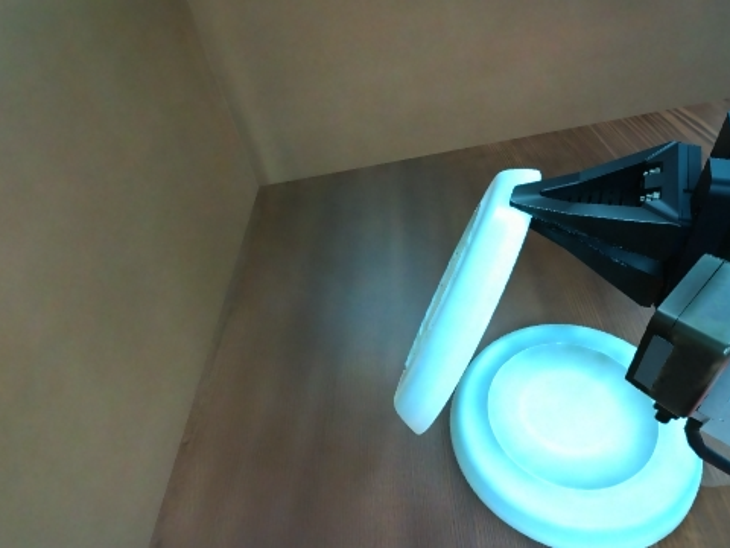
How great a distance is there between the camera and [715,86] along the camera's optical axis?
2.180 feet

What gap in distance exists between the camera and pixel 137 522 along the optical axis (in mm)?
354

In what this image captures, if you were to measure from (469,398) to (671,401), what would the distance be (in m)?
0.225

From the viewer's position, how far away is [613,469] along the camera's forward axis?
0.312 m

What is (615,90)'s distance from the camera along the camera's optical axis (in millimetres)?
656

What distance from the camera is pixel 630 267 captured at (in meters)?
0.203

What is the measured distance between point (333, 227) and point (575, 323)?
12.37 inches

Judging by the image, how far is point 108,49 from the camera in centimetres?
38.9

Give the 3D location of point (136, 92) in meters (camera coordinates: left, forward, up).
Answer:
(0.200, 0.420, 0.160)

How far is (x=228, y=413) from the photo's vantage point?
0.434m

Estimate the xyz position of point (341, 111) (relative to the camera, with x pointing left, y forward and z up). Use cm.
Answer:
(3.1, 64.4, 22.3)

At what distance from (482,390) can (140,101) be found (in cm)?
38.9

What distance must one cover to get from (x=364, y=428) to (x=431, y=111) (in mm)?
451

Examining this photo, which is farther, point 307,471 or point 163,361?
point 163,361

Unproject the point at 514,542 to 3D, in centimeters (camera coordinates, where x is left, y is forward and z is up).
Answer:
(-10.4, 31.9, -18.6)

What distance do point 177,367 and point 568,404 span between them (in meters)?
0.336

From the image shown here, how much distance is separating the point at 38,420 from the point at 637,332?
46.4 cm

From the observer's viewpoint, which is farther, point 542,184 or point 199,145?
point 199,145

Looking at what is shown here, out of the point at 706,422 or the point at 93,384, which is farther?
the point at 93,384

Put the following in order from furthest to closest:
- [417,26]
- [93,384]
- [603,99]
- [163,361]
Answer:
[603,99] → [417,26] → [163,361] → [93,384]

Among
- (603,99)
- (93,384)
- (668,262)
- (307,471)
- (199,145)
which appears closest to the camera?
(668,262)

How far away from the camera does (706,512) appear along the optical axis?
1.018 feet

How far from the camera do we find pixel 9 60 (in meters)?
0.292
